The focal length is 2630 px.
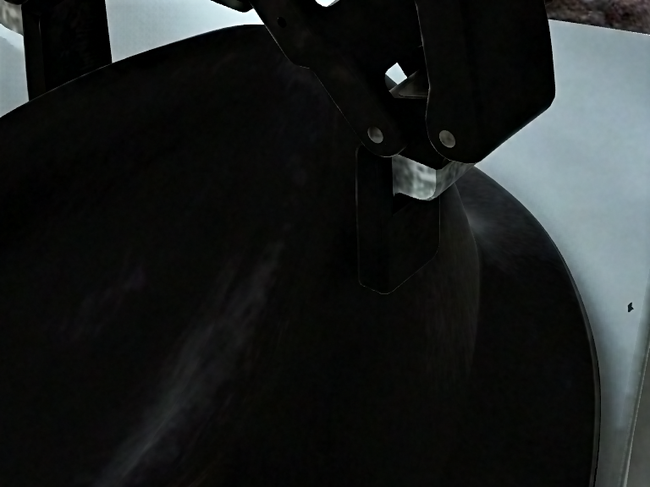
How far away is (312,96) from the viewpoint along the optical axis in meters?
0.58

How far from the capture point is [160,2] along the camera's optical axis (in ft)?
2.54

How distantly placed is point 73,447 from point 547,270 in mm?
172

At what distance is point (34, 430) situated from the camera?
1.881ft

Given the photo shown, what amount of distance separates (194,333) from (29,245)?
50 millimetres

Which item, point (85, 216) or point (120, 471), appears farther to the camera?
point (85, 216)

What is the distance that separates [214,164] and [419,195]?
0.210 ft

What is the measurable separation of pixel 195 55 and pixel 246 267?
2.28 inches

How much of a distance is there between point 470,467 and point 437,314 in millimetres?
46

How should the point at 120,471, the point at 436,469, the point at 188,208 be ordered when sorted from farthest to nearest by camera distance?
1. the point at 436,469
2. the point at 188,208
3. the point at 120,471

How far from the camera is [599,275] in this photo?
27.94 inches

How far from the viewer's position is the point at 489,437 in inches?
25.44

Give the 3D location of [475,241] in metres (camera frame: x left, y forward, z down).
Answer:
(-0.038, 0.657, -0.001)

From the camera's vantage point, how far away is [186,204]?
1.930ft

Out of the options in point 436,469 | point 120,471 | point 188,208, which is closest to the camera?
point 120,471

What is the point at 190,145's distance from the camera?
593 mm

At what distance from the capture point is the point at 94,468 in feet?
1.82

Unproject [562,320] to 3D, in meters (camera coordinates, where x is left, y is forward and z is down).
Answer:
(-0.062, 0.681, 0.020)

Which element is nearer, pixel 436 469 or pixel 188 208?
pixel 188 208

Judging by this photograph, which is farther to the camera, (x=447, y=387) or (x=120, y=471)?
(x=447, y=387)

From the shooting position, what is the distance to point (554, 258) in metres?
0.70

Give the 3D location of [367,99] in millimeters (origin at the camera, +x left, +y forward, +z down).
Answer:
(-9, 532, -29)

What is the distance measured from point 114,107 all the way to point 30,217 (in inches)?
1.23
